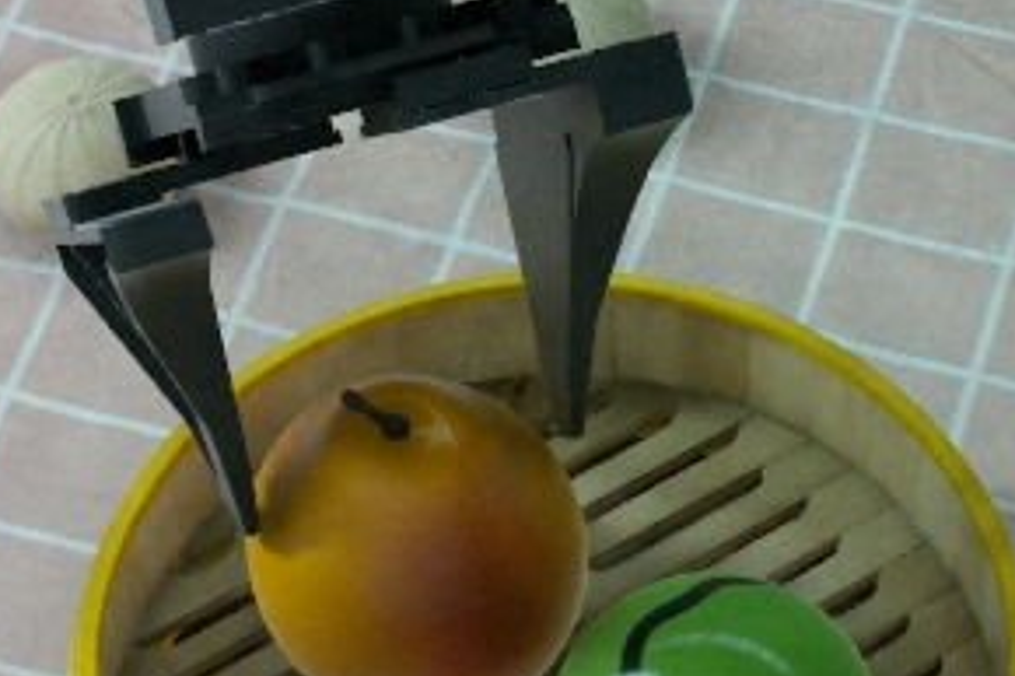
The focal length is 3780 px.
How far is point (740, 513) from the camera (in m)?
0.928
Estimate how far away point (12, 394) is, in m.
0.975
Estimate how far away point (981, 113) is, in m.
1.039
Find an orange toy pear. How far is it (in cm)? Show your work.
Pixel: (414, 565)
Opposite edges: (292, 424), (542, 674)
Span in the image = sqrt((542 - 292)^2 + (674 - 424)^2) = 354 px
True span ≈ 8.1 cm
Depth = focal length * true span / span in the image = 3780 * 8.1 / 354 = 86.5 cm
